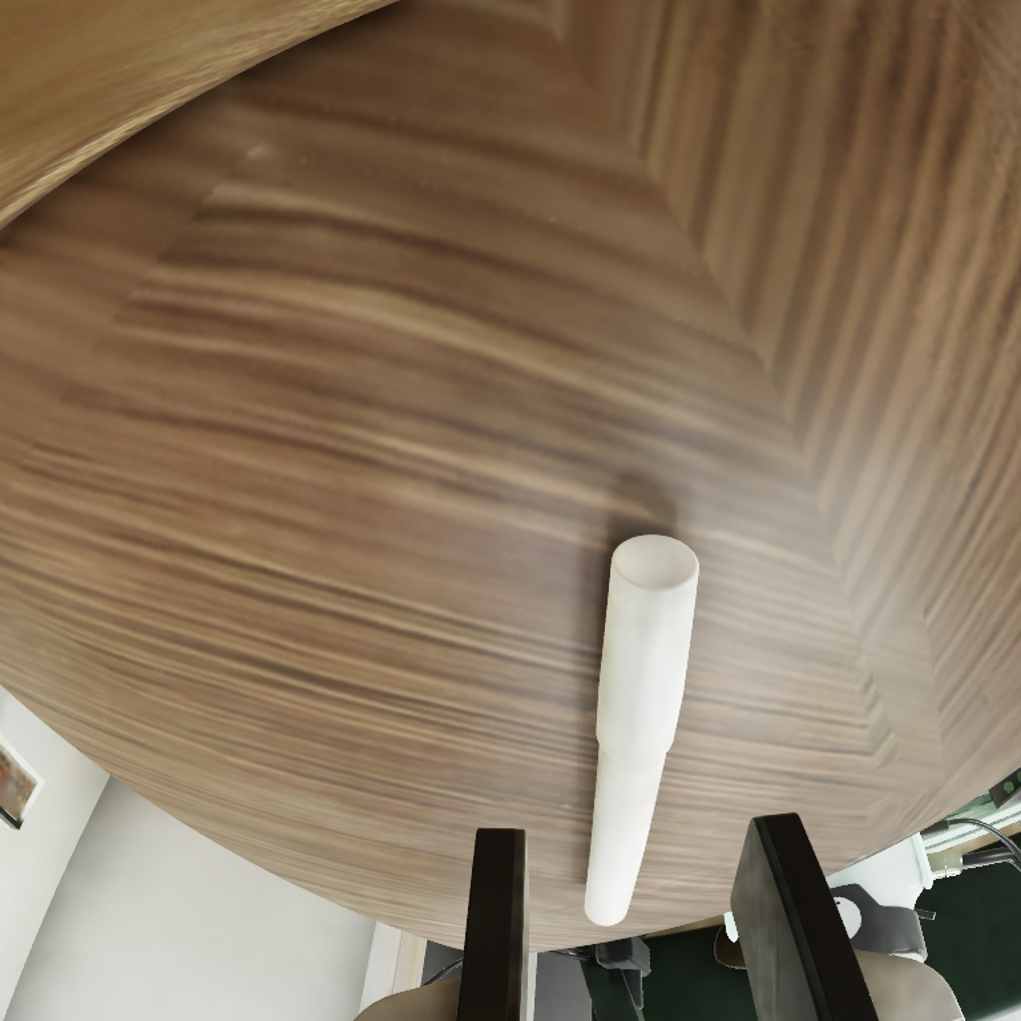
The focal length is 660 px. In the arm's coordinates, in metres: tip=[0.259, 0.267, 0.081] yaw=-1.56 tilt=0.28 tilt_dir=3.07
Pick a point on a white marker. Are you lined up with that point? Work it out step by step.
White marker: at (616, 878)
Where the gripper would land: (625, 709)
Error right in the picture ~ 0.004 m
Error up in the picture ~ -0.077 m
Picture right, in the arm's axes = (cos(yaw), sin(yaw)) = (cos(-1.56), sin(-1.56)) = (0.011, -1.000)
Picture up, in the arm's axes = (-sin(yaw), cos(yaw)) = (1.000, 0.011)
Move = error right * picture right + error up * picture up = 0.004 * (0.011, -1.000) + (-0.077) * (1.000, 0.011) = (-0.077, -0.005) m
Goal = tip + move = (0.259, 0.267) + (-0.077, -0.005) = (0.182, 0.262) m
Distance to move = sqrt((-0.077)**2 + (-0.005)**2) = 0.077 m
Lined up (within 0.02 m)? 0.077 >= 0.02, so no
